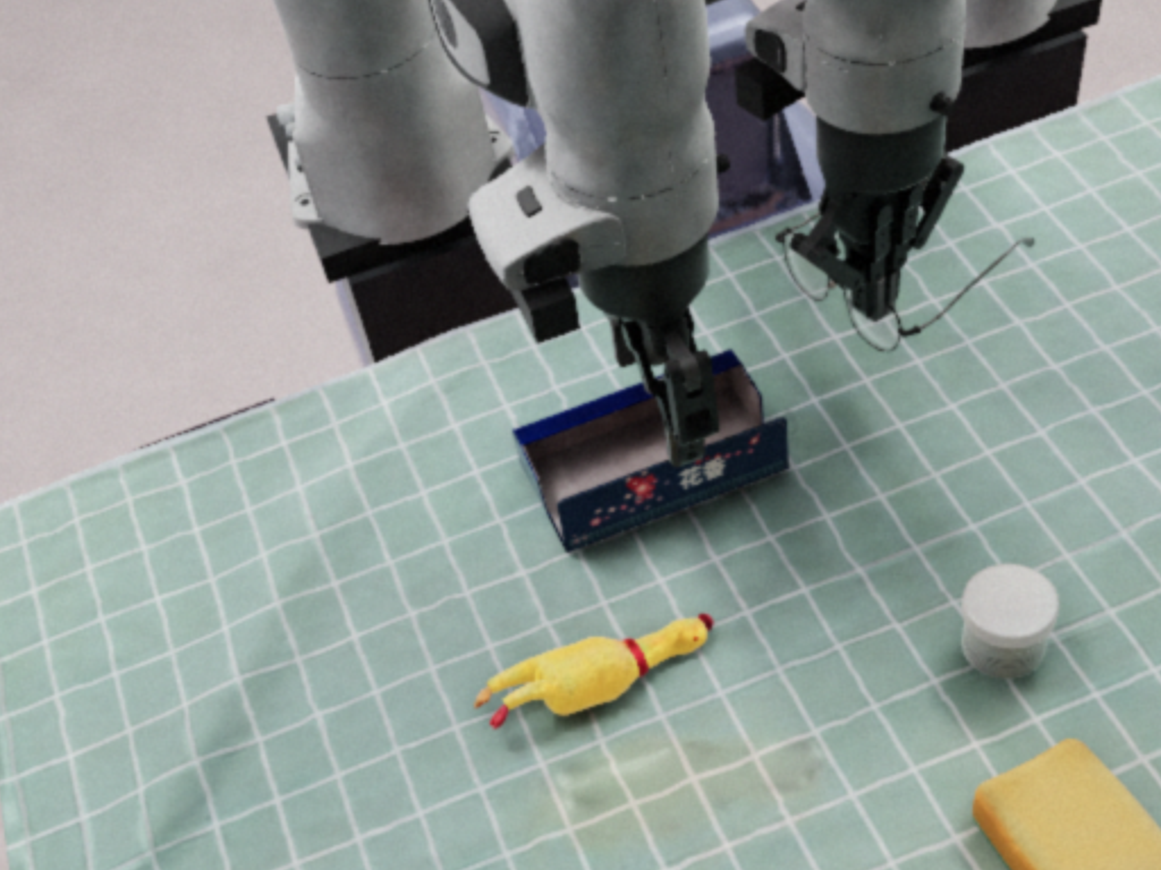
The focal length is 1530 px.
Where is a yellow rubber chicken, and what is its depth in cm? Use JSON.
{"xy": [590, 678], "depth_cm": 91.9}
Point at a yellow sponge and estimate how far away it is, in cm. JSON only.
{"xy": [1048, 841], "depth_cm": 80.7}
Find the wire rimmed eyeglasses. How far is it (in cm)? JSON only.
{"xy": [885, 336], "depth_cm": 102.9}
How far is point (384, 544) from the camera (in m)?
1.041
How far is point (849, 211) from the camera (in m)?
0.922
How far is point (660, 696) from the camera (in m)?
0.935
